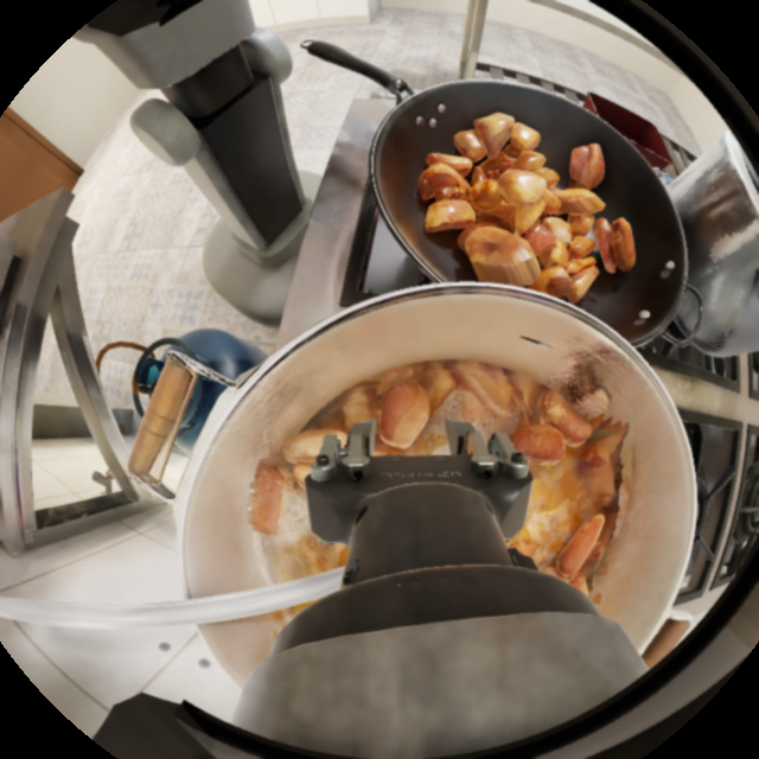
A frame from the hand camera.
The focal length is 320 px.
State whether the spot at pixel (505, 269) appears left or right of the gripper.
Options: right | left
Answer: right
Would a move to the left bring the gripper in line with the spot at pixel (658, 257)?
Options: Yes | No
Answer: No
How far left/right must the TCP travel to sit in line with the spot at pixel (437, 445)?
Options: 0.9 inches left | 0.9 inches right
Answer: 0.9 inches right
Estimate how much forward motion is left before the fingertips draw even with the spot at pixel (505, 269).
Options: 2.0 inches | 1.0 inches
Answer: 1.0 inches
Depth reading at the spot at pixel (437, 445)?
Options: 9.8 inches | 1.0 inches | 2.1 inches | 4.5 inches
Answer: 9.8 inches
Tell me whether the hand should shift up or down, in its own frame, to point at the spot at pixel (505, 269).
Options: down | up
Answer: up
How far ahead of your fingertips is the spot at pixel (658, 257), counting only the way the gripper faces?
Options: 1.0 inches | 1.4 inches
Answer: 1.4 inches
